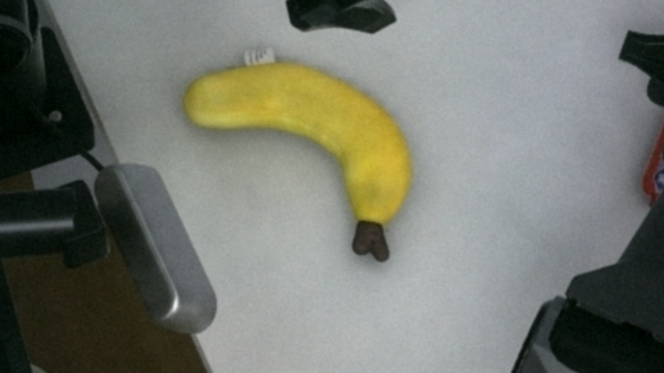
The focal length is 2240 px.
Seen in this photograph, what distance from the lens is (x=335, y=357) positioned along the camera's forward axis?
58.58 inches

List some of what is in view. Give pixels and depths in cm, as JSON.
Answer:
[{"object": "yellow plush banana", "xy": [367, 147], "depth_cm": 151.6}]

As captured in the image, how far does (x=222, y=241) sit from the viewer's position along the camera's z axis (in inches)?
60.22

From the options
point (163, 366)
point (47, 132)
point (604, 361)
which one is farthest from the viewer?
point (163, 366)

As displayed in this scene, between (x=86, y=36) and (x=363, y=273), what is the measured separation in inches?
10.83

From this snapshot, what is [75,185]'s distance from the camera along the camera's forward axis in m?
1.002

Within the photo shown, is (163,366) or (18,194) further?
(163,366)

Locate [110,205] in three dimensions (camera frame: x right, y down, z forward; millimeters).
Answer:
(-101, 9, 1021)

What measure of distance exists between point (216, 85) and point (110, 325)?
82.2 cm

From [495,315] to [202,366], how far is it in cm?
84.4

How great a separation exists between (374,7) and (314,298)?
0.730 feet

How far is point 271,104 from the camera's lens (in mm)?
1539

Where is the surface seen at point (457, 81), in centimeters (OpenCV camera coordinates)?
(8.9, -7.5, 159.3)

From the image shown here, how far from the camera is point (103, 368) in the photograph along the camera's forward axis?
2.304 m

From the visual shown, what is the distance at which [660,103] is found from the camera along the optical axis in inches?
57.81

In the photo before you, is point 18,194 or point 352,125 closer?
point 18,194

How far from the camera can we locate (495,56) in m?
1.603

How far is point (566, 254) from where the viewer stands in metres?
1.526
